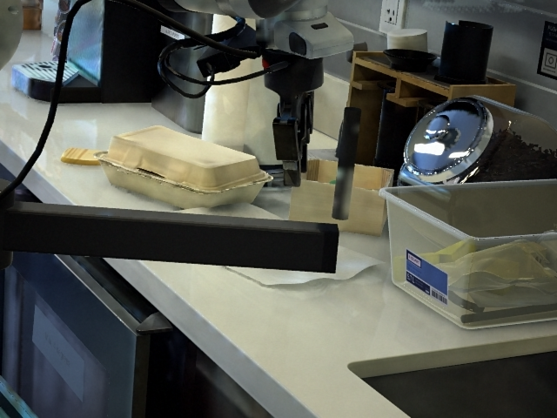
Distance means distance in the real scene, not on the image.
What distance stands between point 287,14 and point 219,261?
0.76 meters

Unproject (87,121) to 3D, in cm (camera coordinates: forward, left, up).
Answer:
(214.9, 33.3, 15.2)

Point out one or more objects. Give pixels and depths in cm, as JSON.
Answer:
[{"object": "drip tray grate", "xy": [34, 71], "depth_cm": 231.2}, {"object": "black cylinder", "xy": [469, 56], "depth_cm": 173.2}, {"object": "takeaway food container", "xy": [209, 182], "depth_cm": 166.4}]

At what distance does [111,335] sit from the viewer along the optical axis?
4.819 ft

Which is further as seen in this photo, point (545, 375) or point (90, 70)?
point (90, 70)

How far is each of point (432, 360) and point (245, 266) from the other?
2.050 feet

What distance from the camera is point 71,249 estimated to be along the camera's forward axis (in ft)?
2.38

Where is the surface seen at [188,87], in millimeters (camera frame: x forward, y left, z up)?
(2131, 156, 210)

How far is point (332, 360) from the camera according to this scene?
1.26 metres

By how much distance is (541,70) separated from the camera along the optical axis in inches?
68.30

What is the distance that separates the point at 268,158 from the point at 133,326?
0.48 metres

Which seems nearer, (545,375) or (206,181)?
(545,375)

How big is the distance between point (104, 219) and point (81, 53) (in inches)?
66.42

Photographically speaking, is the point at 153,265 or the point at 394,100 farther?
the point at 394,100

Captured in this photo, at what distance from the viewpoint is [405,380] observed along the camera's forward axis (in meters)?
1.30

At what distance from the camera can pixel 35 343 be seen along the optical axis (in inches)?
69.33

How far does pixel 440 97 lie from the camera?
184.8 cm

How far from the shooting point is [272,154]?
1827mm
